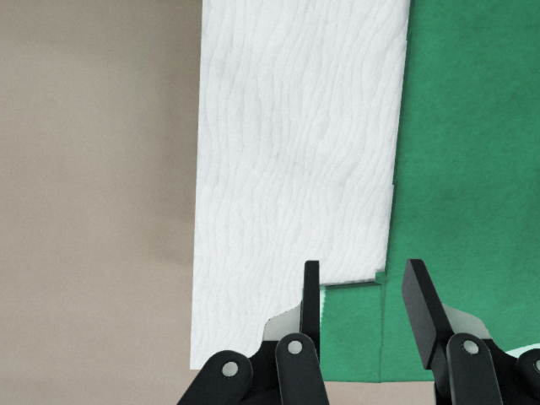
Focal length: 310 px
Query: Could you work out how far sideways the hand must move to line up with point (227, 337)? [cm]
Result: 8.3 left
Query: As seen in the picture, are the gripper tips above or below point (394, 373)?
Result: above
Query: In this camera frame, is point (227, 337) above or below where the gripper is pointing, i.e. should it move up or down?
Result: down
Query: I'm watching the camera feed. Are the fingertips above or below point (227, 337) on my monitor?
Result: above
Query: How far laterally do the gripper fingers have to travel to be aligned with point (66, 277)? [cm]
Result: 25.0 left
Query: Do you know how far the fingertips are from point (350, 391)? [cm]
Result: 38.5
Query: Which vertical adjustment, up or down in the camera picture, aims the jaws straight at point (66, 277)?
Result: down
